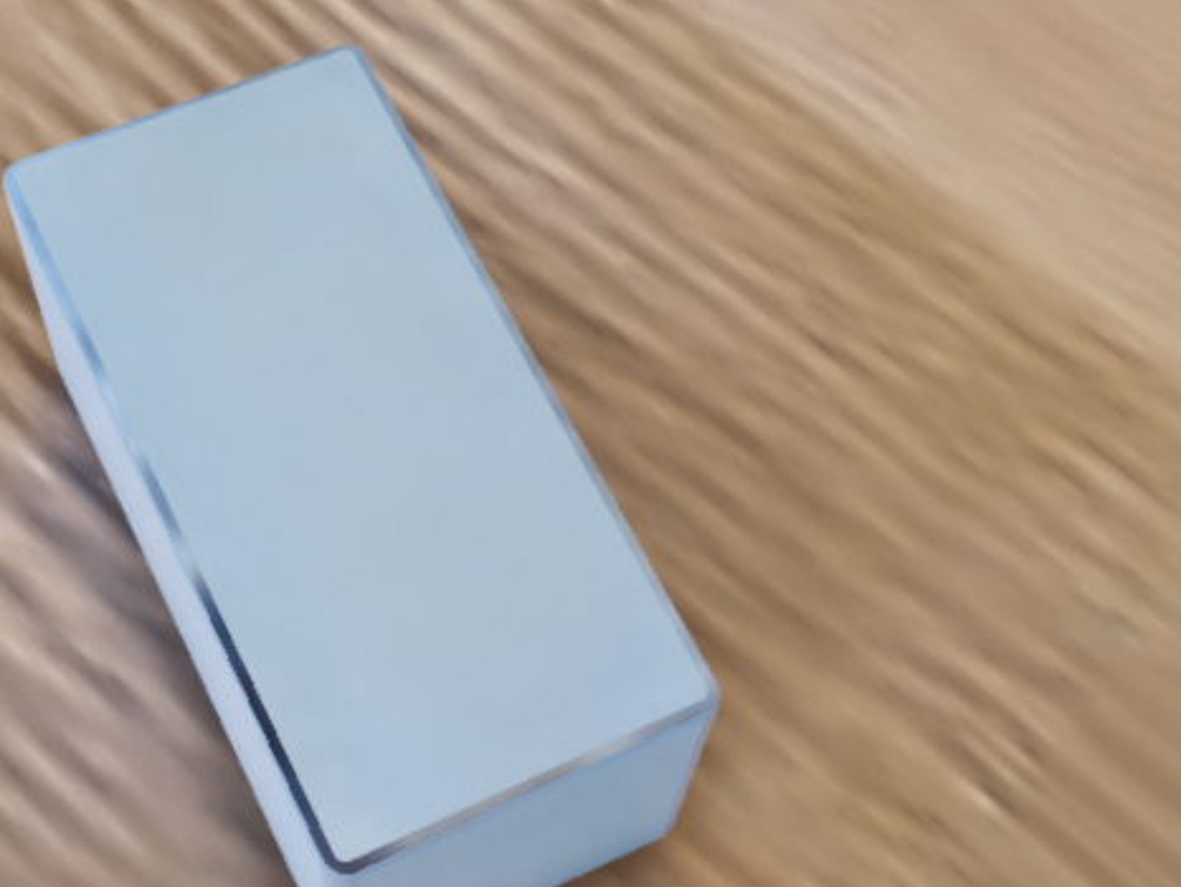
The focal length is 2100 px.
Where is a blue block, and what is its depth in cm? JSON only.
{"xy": [432, 715], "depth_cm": 13.8}
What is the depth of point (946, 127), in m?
0.19
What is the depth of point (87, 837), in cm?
16.4
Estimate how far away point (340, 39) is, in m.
0.20
